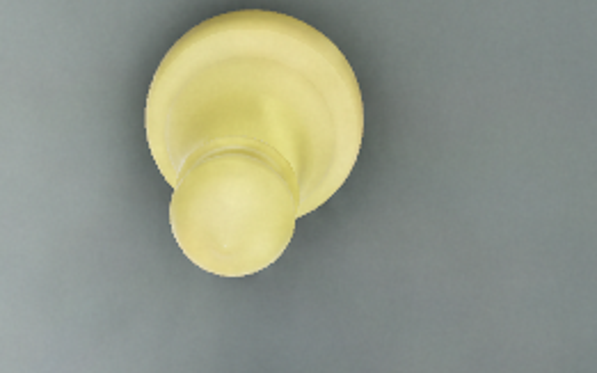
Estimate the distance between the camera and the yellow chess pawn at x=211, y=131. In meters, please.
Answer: 0.157 m.
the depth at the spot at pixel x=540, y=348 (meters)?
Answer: 0.184 m.
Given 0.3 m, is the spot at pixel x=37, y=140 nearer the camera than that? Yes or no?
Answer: Yes.
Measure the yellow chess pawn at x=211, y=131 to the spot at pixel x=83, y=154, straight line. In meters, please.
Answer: 0.026 m.
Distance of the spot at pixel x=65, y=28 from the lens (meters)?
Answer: 0.173 m.
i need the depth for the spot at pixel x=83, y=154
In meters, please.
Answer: 0.178 m.
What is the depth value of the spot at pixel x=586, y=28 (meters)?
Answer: 0.170 m.
